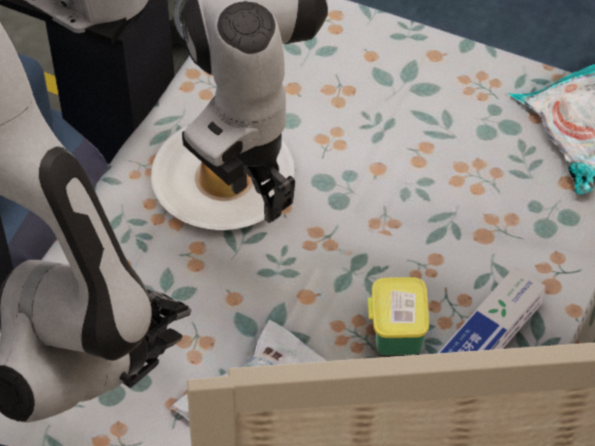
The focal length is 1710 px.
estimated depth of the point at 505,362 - 109cm
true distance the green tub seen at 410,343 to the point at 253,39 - 48cm
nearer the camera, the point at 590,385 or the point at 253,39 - the point at 590,385
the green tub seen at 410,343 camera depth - 224cm
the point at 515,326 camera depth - 227cm
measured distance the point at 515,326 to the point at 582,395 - 113cm
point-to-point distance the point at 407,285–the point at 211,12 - 47cm
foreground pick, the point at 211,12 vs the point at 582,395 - the point at 582,395
